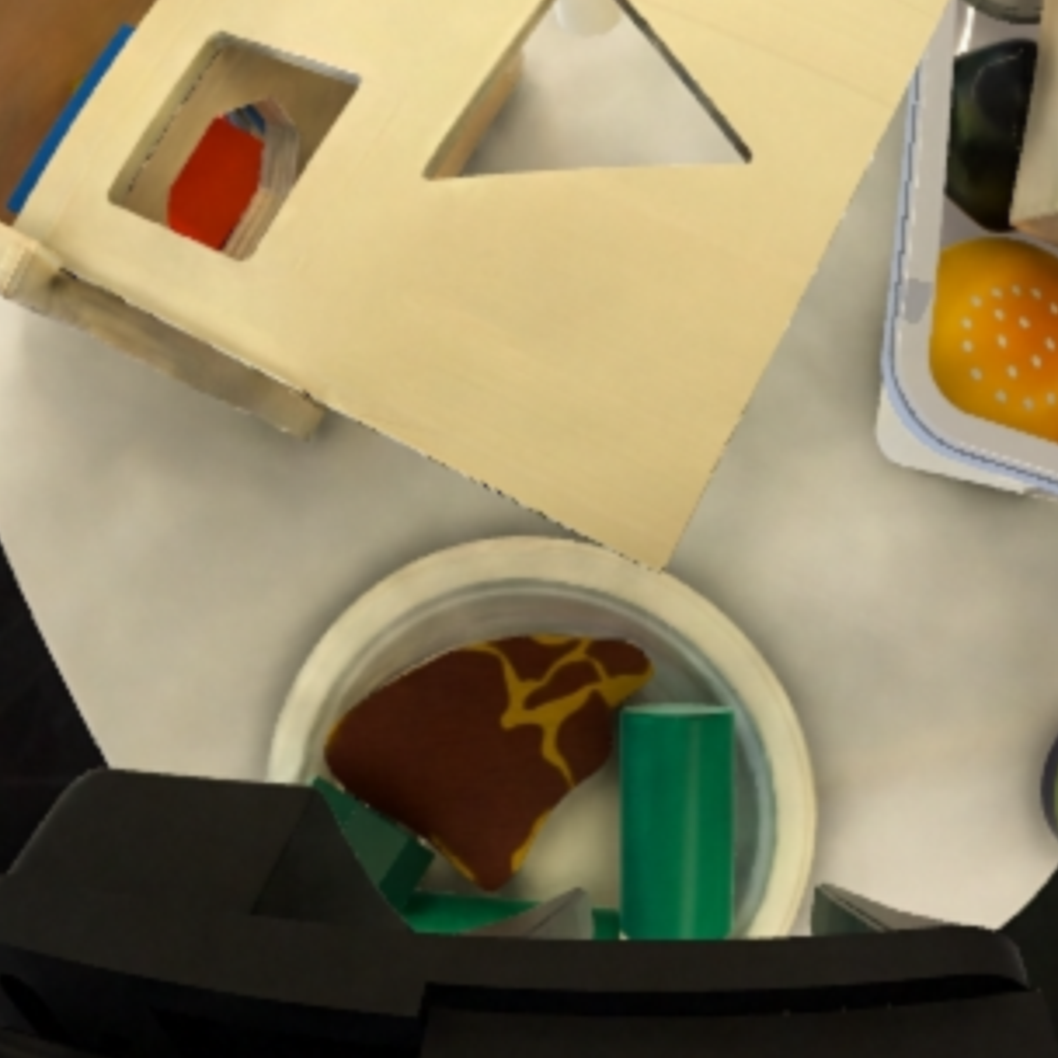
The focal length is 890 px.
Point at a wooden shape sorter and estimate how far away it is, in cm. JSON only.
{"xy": [388, 318], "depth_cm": 12.2}
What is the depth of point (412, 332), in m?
0.12
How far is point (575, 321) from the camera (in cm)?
12.2
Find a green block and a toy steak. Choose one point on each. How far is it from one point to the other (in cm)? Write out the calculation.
Green block: at (659, 770), depth ~ 21.2 cm
Toy steak: at (520, 725), depth ~ 23.2 cm
Difference across the image ~ 3.8 cm
Depth difference = 23.2 - 21.2 = 2.0 cm
Straight-line distance = sqrt(difference across the image**2 + depth difference**2) = sqrt(3.8**2 + 2.0**2) = 4.3 cm
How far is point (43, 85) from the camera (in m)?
0.21
